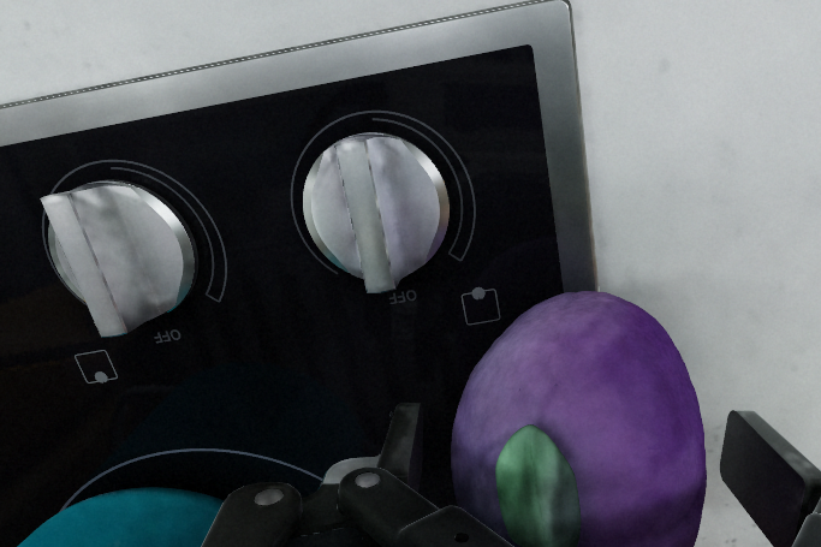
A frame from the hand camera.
> Please estimate how far the spot at pixel 584,215 lies ahead of the gripper tips along its pointing axis. Tell me briefly.
Approx. 8 mm.
> what sideways move puts the gripper in line with the spot at pixel 584,215? Tell me briefly.
About 4 mm right, I think.
